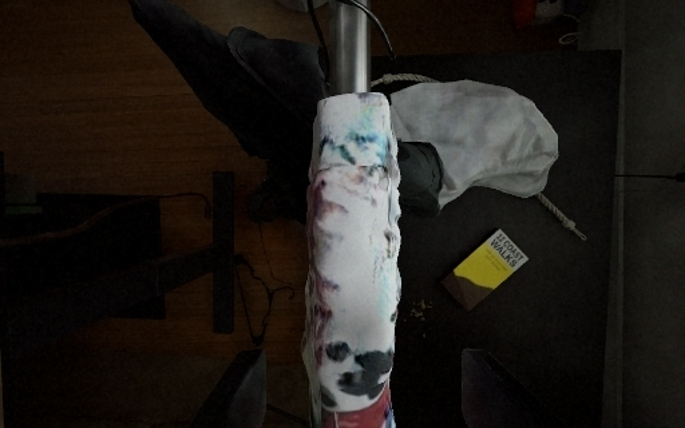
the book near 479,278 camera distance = 50.0 cm.
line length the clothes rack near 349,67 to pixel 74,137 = 150.3 cm.
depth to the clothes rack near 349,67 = 10.6 cm.
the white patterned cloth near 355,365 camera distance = 10.7 cm.
